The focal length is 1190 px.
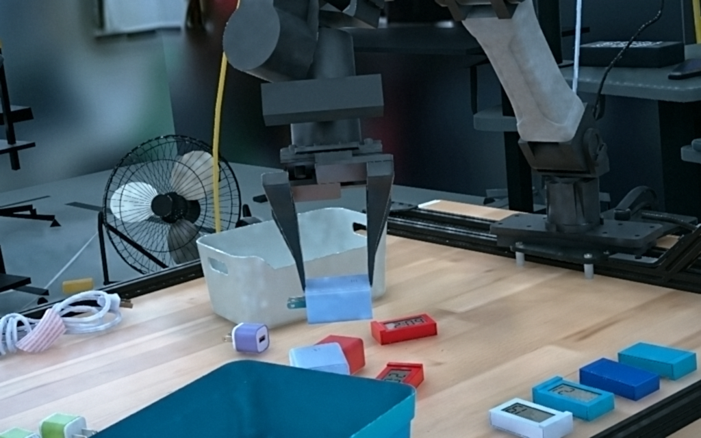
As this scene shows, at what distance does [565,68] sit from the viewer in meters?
2.005

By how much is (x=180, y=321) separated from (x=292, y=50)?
1.654ft

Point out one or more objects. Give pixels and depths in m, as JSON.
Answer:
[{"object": "white timer", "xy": [553, 424], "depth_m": 0.933}, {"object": "red timer", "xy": [389, 337], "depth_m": 1.190}, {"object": "dark blue block", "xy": [595, 376], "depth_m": 1.024}, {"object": "light blue charger", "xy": [339, 304], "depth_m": 0.972}]

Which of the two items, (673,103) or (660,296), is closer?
(660,296)

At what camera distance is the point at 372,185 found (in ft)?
3.055

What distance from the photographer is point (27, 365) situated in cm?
123.9

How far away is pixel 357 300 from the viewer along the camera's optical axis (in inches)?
38.24

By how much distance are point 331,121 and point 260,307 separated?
365mm

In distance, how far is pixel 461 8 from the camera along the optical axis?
121.4 centimetres

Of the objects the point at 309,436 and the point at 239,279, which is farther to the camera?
the point at 239,279

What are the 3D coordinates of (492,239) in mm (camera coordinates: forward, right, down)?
(1478, 177, 25)

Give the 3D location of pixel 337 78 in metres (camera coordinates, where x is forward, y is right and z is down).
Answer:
(0.887, -0.009, -0.105)

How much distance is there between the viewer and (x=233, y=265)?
1.258 meters

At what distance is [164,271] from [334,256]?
0.286 m

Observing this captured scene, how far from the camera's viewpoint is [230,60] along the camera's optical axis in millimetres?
927

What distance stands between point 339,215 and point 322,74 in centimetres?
47.9

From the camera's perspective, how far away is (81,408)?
1105mm

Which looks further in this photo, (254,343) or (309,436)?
(254,343)
